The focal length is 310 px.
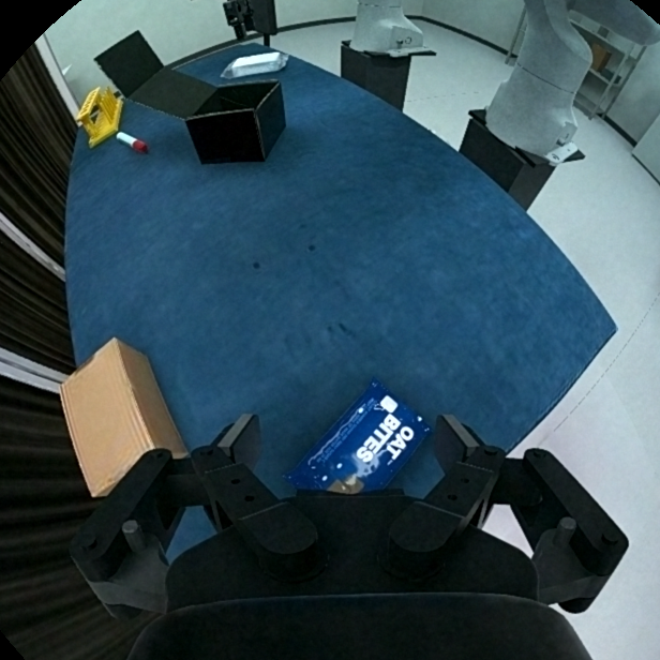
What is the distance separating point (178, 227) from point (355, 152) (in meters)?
0.257

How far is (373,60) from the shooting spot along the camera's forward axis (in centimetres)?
57.8

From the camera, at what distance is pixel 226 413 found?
10.37 inches

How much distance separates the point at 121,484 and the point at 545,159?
0.636 meters

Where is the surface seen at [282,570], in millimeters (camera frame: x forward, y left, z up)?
(46, 10, -45)

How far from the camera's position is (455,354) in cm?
27.4

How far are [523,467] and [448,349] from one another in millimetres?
197

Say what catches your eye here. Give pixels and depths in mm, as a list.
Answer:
- yellow test tube rack (114, 110): 526 mm
- black box (235, 134): 340 mm
- white plastic package (260, 65): 515 mm
- blue snack packet (373, 425): 230 mm

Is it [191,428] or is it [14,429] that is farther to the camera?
[14,429]

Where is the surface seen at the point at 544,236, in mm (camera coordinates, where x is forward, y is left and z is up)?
(328, -280, 132)

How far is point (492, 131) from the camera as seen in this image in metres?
0.413

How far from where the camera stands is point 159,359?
286mm

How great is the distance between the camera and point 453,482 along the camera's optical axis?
0.229ft

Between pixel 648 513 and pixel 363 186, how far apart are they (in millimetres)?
1756

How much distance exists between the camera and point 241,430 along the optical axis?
120 millimetres

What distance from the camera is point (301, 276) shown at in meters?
0.312

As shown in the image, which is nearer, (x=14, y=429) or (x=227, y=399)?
(x=227, y=399)
